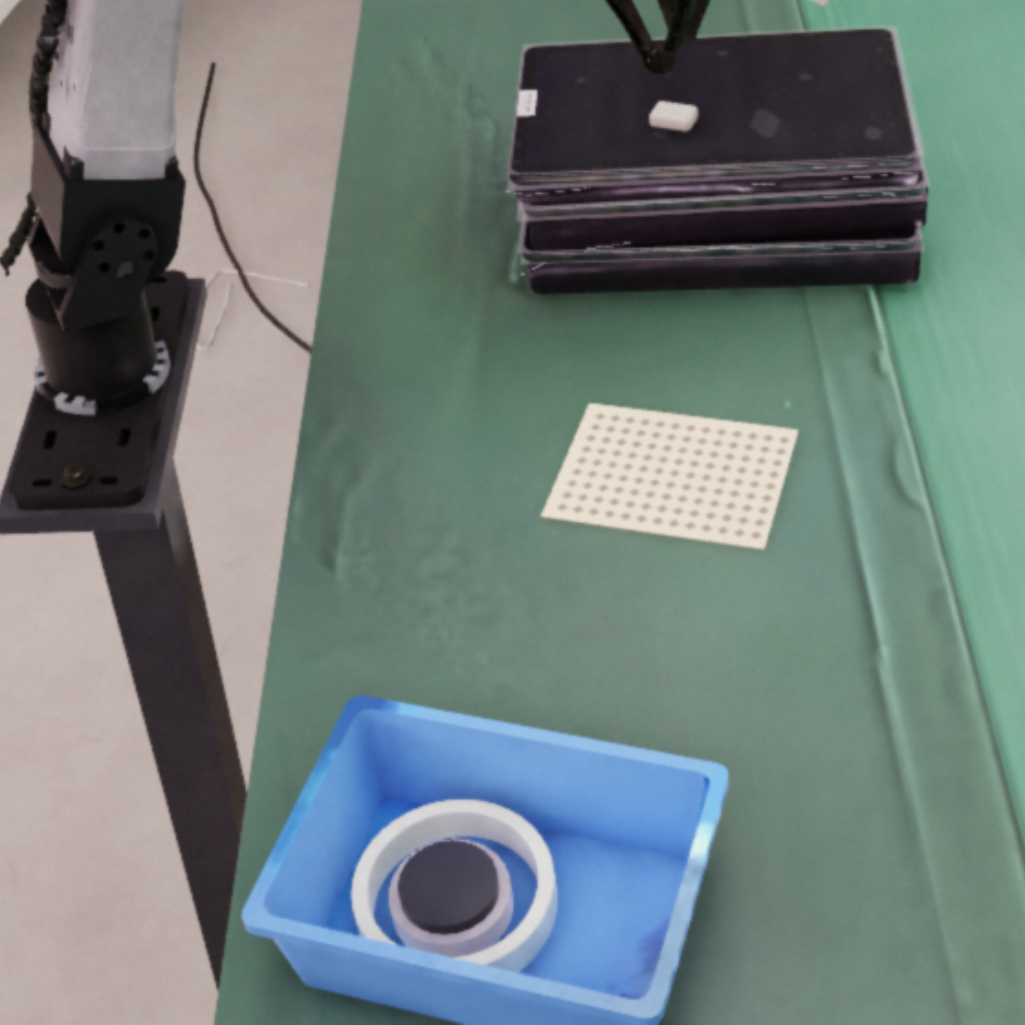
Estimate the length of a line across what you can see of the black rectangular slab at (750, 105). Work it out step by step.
Physical size ≈ 24.1 cm
Endpoints: (515, 117), (912, 98)
Size in pixels = sqrt((912 - 515)^2 + (117 - 98)^2) = 397 px
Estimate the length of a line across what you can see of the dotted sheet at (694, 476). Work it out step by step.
Physical size ≈ 11.9 cm
Endpoints: (566, 458), (780, 489)
Size in pixels = sqrt((780 - 566)^2 + (489 - 458)^2) = 216 px
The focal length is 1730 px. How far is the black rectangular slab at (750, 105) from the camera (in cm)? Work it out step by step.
Depth = focal length * physical size / size in pixels = 1730 * 24.1 / 397 = 105.0 cm
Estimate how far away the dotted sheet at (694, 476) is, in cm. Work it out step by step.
Depth = focal length * physical size / size in pixels = 1730 * 11.9 / 216 = 95.3 cm
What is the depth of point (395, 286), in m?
1.094
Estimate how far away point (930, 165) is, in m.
1.163
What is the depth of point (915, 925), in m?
0.719
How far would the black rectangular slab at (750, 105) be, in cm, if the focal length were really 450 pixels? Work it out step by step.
Depth = focal length * physical size / size in pixels = 450 * 24.1 / 397 = 27.3 cm
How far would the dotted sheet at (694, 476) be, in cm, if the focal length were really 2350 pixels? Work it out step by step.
Depth = focal length * physical size / size in pixels = 2350 * 11.9 / 216 = 129.5 cm
